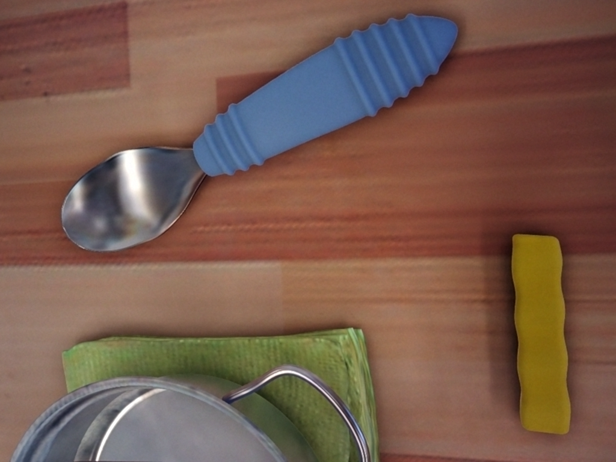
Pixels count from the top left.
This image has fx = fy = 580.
Q: If you measured from the camera, how much farther would the spoon @ (142, 175) be than the yellow wavy stick @ (539, 379)?
[A] 4 centimeters [B] 2 centimeters
A: [A]
Q: For this image, determine the depth of pixel (563, 186).
[A] 16 centimeters [B] 30 centimeters
A: [A]
Q: Next: pixel (57, 184) or pixel (469, 39), which is closer to the camera?
[A] pixel (469, 39) [B] pixel (57, 184)
A: [A]
Q: How far from the camera would you say pixel (343, 340) is?
[A] 17 centimeters [B] 36 centimeters
A: [A]
Q: Pixel (25, 378) is it farther from camera than pixel (296, 125)?
[A] Yes [B] No
A: [A]
Q: How far into the scene is pixel (444, 94), counting from the camera?
[A] 11 centimeters [B] 17 centimeters [C] 40 centimeters [D] 26 centimeters
A: [B]
Q: how far is it the yellow wavy stick @ (539, 379) to the spoon @ (142, 175)
[A] 9 centimeters [B] 13 centimeters
A: [B]
Q: Straight-line distance, pixel (296, 125) to pixel (469, 39)?
[A] 12 centimeters [B] 6 centimeters
A: [B]
